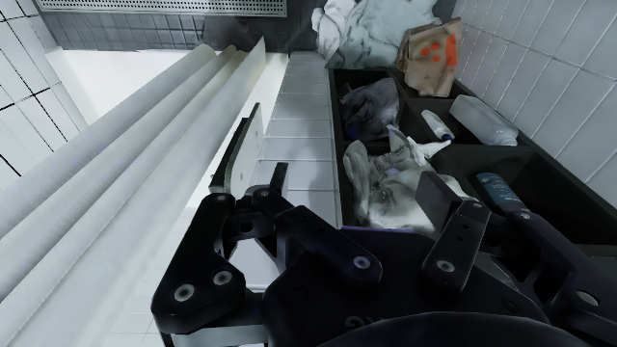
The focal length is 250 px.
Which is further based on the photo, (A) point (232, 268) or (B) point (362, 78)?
(B) point (362, 78)

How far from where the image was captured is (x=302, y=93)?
25.84 inches

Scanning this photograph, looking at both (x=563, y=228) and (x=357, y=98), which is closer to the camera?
(x=563, y=228)

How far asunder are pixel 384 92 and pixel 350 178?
334 millimetres

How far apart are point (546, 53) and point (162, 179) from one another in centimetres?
79.0

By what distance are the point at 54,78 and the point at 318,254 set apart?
1436 mm

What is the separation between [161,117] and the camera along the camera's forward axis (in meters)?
0.51

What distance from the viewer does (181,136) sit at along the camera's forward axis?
1.347 feet

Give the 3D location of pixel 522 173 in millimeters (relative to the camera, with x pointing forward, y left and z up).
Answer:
(544, -473, -1)

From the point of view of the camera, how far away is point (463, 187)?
0.42m

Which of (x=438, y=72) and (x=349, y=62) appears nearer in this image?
(x=438, y=72)

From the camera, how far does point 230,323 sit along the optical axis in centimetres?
6.9

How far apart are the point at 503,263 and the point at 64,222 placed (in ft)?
1.47

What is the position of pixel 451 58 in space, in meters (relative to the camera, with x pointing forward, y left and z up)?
(0.726, -0.423, 0.341)

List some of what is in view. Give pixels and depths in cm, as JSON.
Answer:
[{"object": "brown paper bag", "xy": [439, 52], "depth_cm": 72.5}, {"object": "pale bottle", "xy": [486, 120], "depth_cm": 57.5}]

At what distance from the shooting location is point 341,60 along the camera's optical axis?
82.9 centimetres

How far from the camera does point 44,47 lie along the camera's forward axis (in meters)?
0.96

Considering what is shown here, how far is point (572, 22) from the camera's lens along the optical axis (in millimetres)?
478
